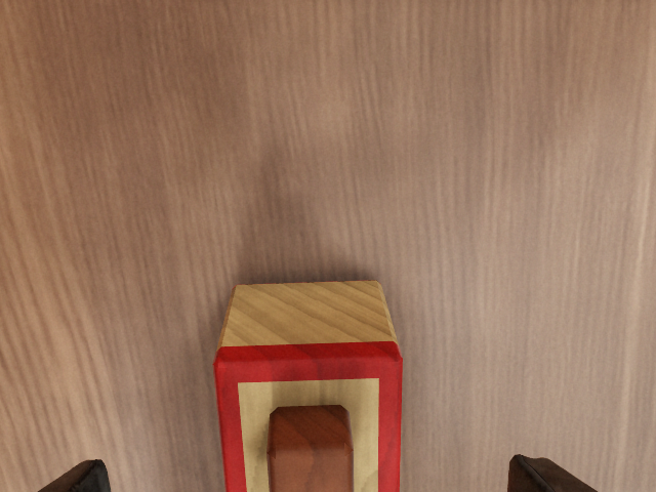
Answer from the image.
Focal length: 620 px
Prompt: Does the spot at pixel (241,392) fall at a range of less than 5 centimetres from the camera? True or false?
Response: false

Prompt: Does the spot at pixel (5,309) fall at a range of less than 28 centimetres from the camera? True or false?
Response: true

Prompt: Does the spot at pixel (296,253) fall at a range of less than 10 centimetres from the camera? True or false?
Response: false

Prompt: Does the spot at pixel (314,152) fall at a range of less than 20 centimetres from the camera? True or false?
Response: true

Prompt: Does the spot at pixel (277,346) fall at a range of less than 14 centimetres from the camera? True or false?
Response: true

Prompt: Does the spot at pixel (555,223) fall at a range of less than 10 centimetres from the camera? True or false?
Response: false

